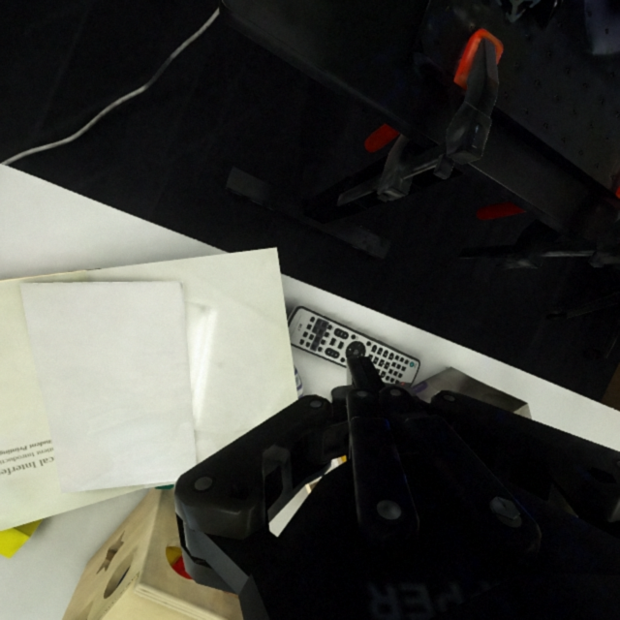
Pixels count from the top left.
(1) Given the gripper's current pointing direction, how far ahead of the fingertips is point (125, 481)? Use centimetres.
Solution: 12.9 cm
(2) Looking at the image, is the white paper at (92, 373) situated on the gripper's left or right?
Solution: Left
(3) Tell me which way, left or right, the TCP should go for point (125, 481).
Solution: Left
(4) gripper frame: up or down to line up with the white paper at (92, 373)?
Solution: Down
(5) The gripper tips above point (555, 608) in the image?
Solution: Yes
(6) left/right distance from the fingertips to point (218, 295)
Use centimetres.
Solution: 11.0 cm to the left
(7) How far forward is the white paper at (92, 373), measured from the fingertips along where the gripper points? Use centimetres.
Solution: 13.5 cm
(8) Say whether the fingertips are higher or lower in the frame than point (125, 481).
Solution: Higher
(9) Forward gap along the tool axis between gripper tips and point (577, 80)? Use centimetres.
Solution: 16.1 cm
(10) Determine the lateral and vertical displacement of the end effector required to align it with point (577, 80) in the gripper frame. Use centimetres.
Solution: 22.1 cm to the right / 20.4 cm up
